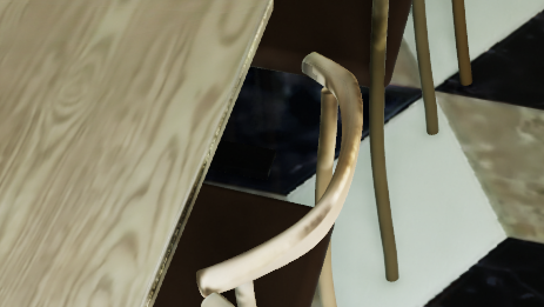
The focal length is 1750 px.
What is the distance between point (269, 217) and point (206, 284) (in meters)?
0.479

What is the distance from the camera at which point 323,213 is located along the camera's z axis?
2214 mm

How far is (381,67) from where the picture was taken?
282.5cm

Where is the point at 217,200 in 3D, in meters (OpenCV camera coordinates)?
(-0.082, 0.071, 2.638)

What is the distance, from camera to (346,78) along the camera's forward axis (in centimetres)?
240.5

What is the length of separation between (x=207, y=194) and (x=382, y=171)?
442 millimetres

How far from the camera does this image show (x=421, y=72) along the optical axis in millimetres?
3319

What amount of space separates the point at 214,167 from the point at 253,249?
3.851 ft

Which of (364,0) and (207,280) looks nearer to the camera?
(207,280)

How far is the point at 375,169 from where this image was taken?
297.9cm

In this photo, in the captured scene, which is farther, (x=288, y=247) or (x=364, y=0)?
(x=364, y=0)

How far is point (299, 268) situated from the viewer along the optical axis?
100.04 inches

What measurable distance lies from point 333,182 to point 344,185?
0.71 inches

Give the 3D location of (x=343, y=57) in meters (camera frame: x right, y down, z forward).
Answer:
(0.118, -0.158, 2.867)

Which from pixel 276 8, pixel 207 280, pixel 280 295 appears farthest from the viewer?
pixel 276 8

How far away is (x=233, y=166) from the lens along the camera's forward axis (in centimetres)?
333.3

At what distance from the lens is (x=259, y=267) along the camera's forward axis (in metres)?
2.175

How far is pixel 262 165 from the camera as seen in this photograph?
3336 millimetres

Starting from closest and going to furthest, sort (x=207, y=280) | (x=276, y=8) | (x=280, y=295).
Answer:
(x=207, y=280) → (x=280, y=295) → (x=276, y=8)

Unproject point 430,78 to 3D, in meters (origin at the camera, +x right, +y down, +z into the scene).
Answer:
(0.302, -0.143, 3.330)

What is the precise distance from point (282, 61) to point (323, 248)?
0.416m

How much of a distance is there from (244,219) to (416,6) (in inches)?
30.03

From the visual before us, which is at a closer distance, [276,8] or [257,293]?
[257,293]
